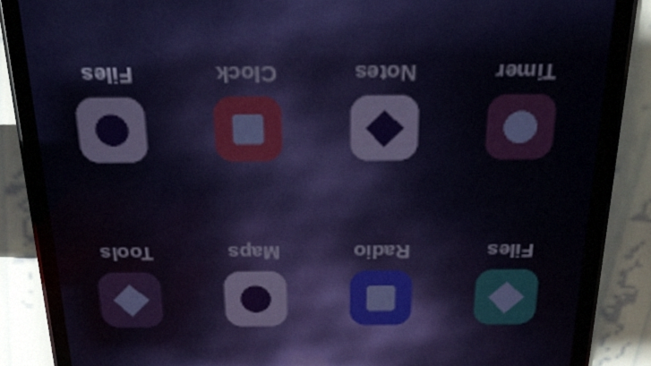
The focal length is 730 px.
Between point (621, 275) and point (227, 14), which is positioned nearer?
point (227, 14)

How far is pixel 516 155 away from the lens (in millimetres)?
92

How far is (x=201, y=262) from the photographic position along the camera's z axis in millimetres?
97

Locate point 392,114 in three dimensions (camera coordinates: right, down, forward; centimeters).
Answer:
(0.8, -0.9, 9.0)

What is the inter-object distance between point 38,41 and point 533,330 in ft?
0.24

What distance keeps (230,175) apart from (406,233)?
24 mm

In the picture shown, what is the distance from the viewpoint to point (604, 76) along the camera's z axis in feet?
0.29

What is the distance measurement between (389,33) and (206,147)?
27mm

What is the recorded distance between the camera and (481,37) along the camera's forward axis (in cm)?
8.7

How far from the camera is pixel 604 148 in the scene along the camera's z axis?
9.2 cm

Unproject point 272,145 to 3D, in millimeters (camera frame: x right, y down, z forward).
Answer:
(-7, -5, 91)

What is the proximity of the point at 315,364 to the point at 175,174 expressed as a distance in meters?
0.03

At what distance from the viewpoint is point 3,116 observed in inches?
3.87

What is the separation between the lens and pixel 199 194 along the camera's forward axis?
0.307ft

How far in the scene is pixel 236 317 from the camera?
100 millimetres

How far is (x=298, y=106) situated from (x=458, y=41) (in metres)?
0.02

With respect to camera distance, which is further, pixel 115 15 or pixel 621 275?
pixel 621 275

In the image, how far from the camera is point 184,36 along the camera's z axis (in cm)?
8.7

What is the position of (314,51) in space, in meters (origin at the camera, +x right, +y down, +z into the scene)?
(-0.001, -0.016, 0.087)

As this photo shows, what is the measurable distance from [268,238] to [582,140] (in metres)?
0.04
